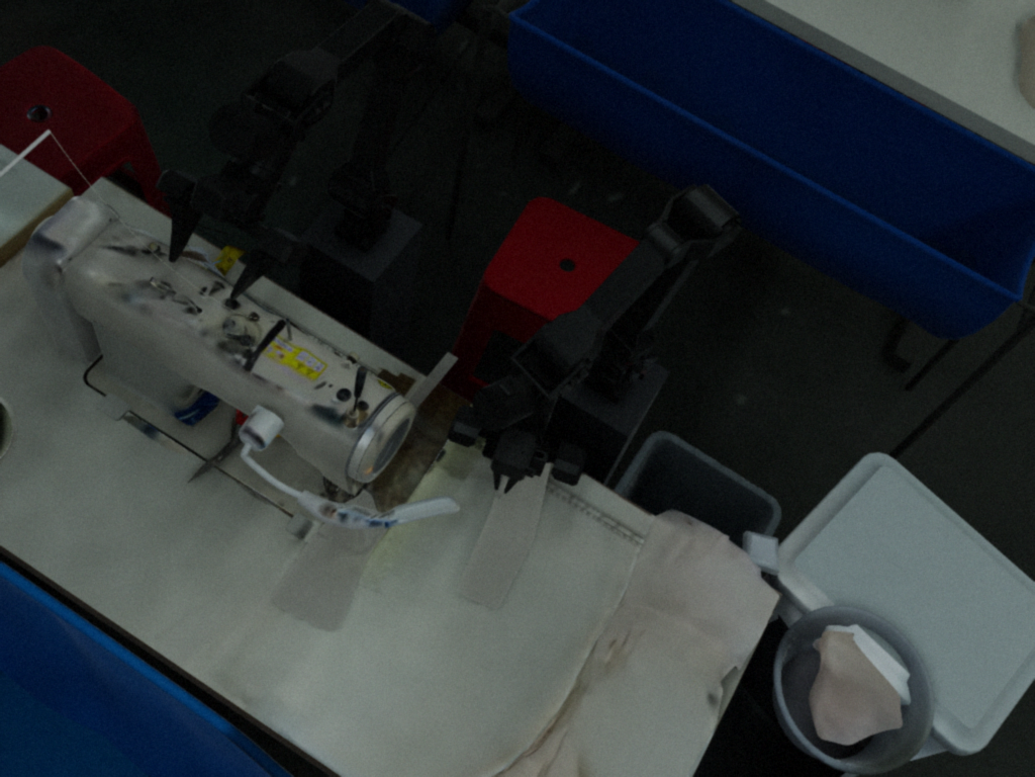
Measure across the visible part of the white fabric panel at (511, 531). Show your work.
True size ≈ 7.2 cm
Edge pixels: (486, 521), (533, 541)
Size in the image = √((533 − 486)² + (541 − 521)²) = 51 px
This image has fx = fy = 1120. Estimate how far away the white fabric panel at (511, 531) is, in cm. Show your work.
Distance from the camera = focal length × true size ÷ size in the image = 1120 × 7.2 ÷ 51 = 158.1 cm
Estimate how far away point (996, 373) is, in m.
2.833
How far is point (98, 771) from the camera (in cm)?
171.9
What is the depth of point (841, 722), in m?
1.622
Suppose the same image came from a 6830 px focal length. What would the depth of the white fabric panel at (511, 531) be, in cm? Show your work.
Distance from the camera = focal length × true size ÷ size in the image = 6830 × 7.2 ÷ 51 = 964.2 cm
